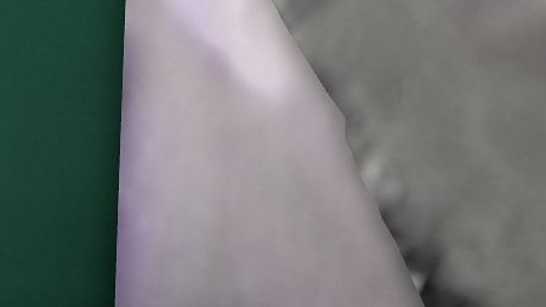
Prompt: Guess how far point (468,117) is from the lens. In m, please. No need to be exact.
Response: Depth: 0.10 m.

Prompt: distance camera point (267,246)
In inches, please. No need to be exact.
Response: Approximately 4 in.

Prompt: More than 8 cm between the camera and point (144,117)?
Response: yes

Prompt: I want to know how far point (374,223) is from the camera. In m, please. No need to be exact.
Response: The depth is 0.11 m.

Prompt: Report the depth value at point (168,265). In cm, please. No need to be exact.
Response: It's 11 cm away.

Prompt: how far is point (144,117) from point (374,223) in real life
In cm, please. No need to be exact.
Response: I get 3 cm.

